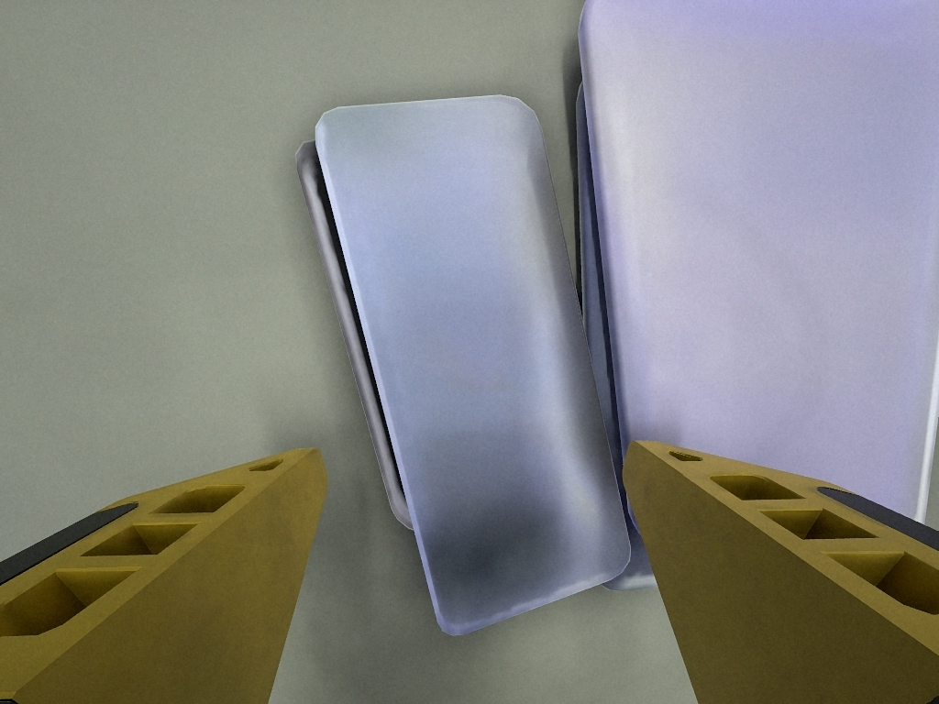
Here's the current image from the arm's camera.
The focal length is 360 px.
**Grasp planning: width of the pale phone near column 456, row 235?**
~6.4 cm

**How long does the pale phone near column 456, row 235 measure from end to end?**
~16.0 cm

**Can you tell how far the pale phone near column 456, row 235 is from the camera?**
~10.2 cm

